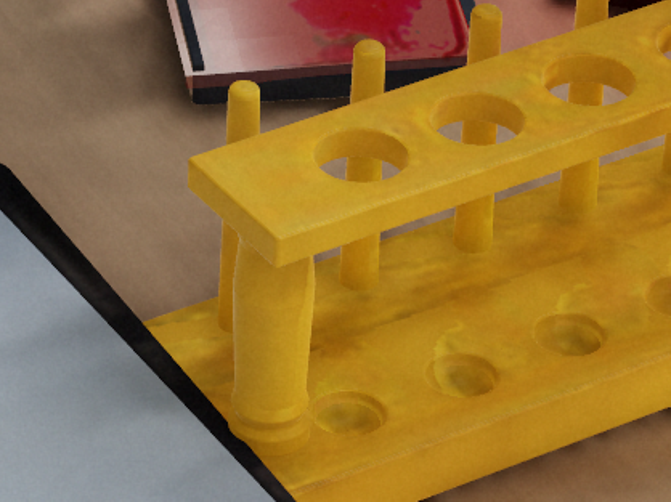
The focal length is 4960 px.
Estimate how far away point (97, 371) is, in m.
1.166
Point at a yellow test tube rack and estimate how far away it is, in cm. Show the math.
Position in the image: (511, 371)
Endpoints: (367, 40), (507, 467)
Size in pixels = sqrt((507 - 367)^2 + (467 - 40)^2) = 449 px
Physical size: about 10.5 cm
Depth = focal length * physical size / size in pixels = 4960 * 10.5 / 449 = 116.0 cm
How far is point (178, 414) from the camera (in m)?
1.150
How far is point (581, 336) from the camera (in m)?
1.190
